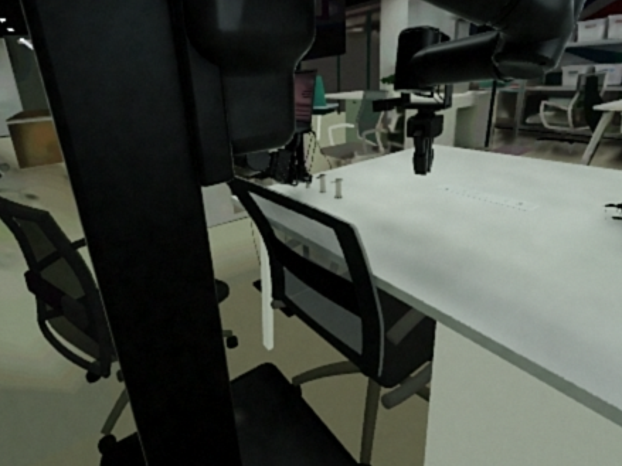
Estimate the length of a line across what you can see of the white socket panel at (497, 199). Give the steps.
Real size ≈ 28.1 cm
Opposite edges: (442, 185), (533, 208)
Apparent size = sqrt((533 - 442)^2 + (208 - 185)^2) = 94 px
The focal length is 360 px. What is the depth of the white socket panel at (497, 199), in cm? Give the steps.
Distance from the camera = focal length * real size / apparent size = 360 * 28.1 / 94 = 107.6 cm
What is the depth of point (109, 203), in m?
0.502
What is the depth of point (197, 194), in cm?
57.1
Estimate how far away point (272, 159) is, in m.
1.079
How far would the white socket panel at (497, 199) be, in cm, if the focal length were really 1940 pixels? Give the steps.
Distance from the camera = focal length * real size / apparent size = 1940 * 28.1 / 94 = 579.9 cm
